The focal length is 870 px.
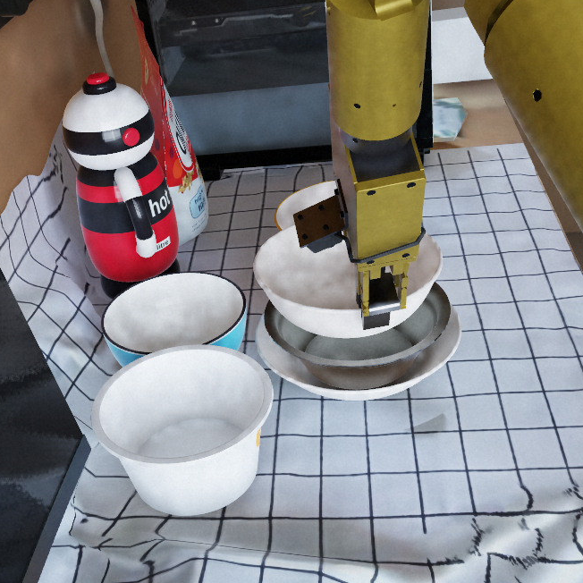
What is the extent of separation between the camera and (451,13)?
1.396m

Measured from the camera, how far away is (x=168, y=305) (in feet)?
2.882

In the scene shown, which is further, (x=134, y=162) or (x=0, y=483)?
(x=134, y=162)

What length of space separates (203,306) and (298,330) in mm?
104

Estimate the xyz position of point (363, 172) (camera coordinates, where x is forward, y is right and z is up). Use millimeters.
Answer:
(501, 41, 68)

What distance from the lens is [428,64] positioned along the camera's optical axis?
43.07 inches

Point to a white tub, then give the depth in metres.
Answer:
(206, 415), 0.769 metres

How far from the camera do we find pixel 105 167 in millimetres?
872

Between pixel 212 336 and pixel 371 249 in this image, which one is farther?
pixel 212 336

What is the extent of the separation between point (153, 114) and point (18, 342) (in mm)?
466

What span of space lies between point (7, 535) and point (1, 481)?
3.2cm

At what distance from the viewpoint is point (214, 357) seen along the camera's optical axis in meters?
0.743

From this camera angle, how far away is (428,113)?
112.8 centimetres

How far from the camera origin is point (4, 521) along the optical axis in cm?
51.0

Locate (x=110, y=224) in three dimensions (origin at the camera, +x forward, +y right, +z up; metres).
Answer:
(0.895, -0.187, 0.069)

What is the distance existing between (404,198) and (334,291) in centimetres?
32.7

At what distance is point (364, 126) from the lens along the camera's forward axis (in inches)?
18.71

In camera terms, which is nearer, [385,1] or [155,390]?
[385,1]
